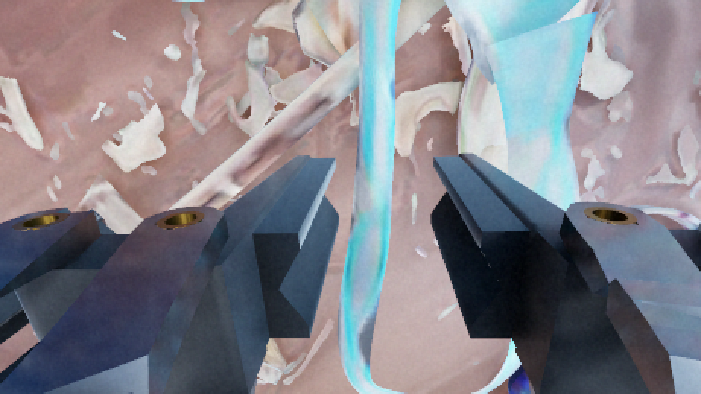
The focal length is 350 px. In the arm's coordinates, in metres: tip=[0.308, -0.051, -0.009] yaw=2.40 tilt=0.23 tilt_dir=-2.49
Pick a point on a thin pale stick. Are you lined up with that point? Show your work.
Thin pale stick: at (288, 131)
Going straight down, the gripper lands at: (376, 177)
Error right in the image: about -0.032 m
Error up in the image: about 0.020 m
Image right, in the arm's axes = (cos(yaw), sin(yaw)) = (cos(2.40), sin(2.40)) = (-0.737, 0.675)
Image up, in the arm's axes = (-sin(yaw), cos(yaw)) = (-0.675, -0.737)
Move = error right * image right + error up * image up = -0.032 * (-0.737, 0.675) + 0.020 * (-0.675, -0.737) = (0.010, -0.036) m
Goal = tip + move = (0.308, -0.051) + (0.010, -0.036) = (0.318, -0.087) m
Distance to move = sqrt(0.010^2 + (-0.036)^2) = 0.037 m
Lined up (within 0.02 m)? 0.037 >= 0.02, so no
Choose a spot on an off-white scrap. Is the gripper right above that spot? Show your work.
Off-white scrap: at (31, 137)
Going straight down, the gripper lands at: (376, 177)
Error right in the image: about -0.177 m
Error up in the image: about 0.023 m
Image right, in the arm's axes = (cos(yaw), sin(yaw)) = (cos(2.40), sin(2.40)) = (-0.737, 0.675)
Image up, in the arm's axes = (-sin(yaw), cos(yaw)) = (-0.675, -0.737)
Move = error right * image right + error up * image up = -0.177 * (-0.737, 0.675) + 0.023 * (-0.675, -0.737) = (0.115, -0.136) m
Goal = tip + move = (0.308, -0.051) + (0.115, -0.136) = (0.423, -0.187) m
Distance to move = sqrt(0.115^2 + (-0.136)^2) = 0.178 m
Lined up (within 0.02 m)? 0.178 >= 0.02, so no
